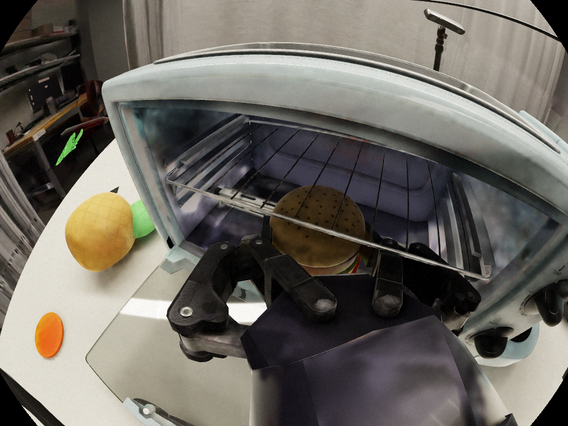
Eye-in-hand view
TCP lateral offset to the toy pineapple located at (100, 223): left 8.4 inches
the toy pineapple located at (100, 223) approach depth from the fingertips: 0.5 inches
